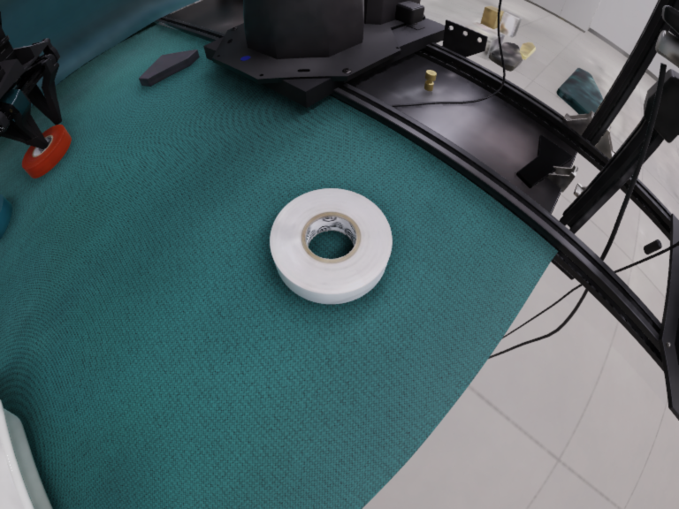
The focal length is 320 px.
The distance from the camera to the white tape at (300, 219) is 7.9 inches.
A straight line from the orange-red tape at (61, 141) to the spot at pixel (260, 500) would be 16.1 inches long.
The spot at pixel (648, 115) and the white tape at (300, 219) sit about 9.5 inches from each other.
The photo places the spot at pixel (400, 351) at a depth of 7.2 inches.
